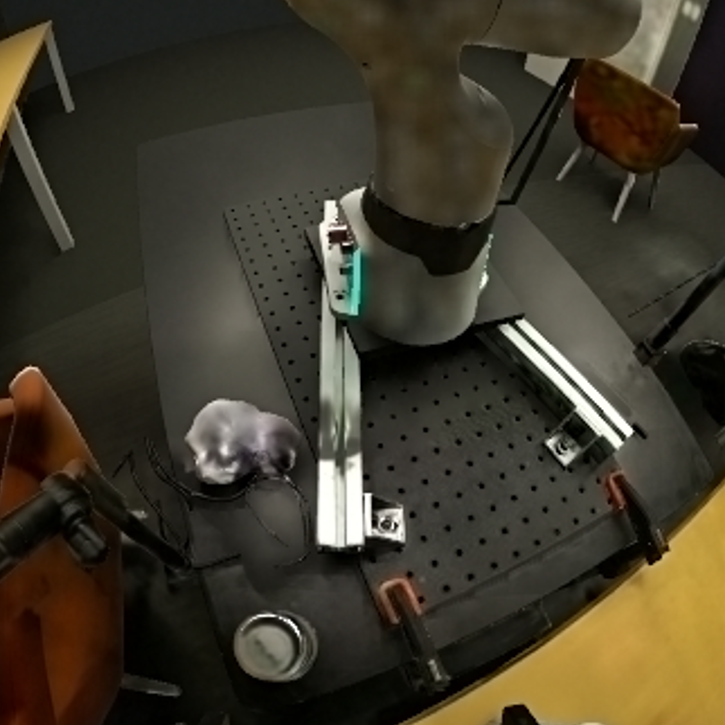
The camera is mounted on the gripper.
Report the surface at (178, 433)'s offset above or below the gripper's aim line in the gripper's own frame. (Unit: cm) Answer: 10.3 cm up
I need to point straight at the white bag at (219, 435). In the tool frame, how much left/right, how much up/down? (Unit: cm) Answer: 12.2 cm left, then 10.1 cm up
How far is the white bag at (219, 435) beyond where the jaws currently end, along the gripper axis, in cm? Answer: 27.9 cm
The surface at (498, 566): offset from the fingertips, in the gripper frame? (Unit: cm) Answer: 13.7 cm right, then 2.2 cm down, then 26.5 cm forward
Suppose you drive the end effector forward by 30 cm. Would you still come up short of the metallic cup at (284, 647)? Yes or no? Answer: no
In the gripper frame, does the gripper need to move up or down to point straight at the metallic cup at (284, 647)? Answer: down
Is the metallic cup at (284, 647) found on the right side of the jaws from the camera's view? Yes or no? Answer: no
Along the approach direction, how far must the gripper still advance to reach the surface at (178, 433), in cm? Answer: 32.9 cm
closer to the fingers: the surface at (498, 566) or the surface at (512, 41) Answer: the surface at (498, 566)
